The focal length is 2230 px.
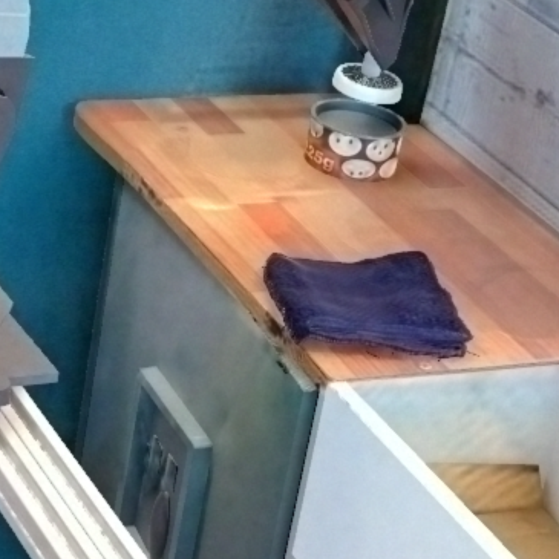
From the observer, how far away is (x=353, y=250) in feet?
4.498

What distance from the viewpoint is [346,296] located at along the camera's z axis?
129.0 cm

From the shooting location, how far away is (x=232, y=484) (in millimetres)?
1326

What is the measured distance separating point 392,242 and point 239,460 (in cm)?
17.7

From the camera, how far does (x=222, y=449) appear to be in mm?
1340

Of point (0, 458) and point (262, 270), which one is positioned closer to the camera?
point (0, 458)

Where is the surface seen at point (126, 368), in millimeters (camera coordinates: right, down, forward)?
(-102, 59, 1491)

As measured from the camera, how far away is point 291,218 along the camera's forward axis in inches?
55.07

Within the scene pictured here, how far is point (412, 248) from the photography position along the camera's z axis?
138.8 centimetres

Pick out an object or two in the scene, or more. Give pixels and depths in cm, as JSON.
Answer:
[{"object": "patterned round tin", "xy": [356, 134], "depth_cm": 145.5}, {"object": "purple towel", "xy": [316, 296], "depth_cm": 127.6}]

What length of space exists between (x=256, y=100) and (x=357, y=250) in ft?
0.777

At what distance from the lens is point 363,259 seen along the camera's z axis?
4.386ft

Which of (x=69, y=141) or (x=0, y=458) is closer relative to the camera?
(x=0, y=458)

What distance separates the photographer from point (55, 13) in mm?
1481

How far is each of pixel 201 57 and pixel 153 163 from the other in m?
0.137

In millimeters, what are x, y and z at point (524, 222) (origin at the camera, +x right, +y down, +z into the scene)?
(158, -37, 1456)

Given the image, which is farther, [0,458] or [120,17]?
[120,17]

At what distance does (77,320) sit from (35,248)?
0.073m
